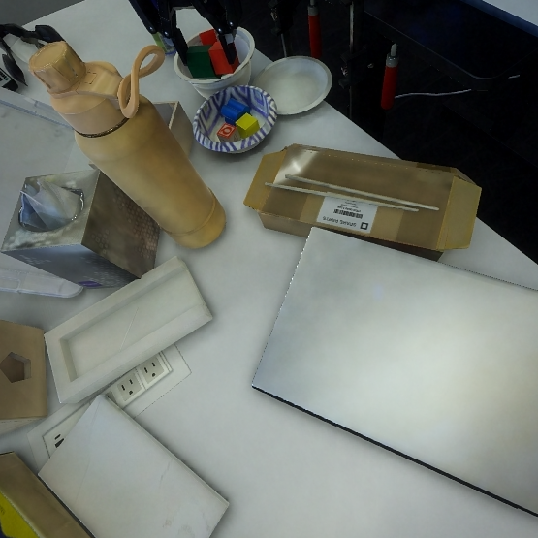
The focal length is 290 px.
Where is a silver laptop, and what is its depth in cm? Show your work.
Position in the image: (448, 381)
Endpoints: (401, 456), (455, 266)
Size in pixels = sqrt((455 - 401)**2 + (456 - 266)**2) = 198 px
True size ~ 22.6 cm
Depth = focal length * true size / size in pixels = 290 * 22.6 / 198 = 33.1 cm
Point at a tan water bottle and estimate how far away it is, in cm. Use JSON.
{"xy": [172, 174], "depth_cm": 34.0}
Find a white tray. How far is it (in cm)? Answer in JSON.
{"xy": [106, 355], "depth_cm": 41.7}
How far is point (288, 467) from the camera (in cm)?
35.2
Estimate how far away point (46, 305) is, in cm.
47.3
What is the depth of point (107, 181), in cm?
38.3
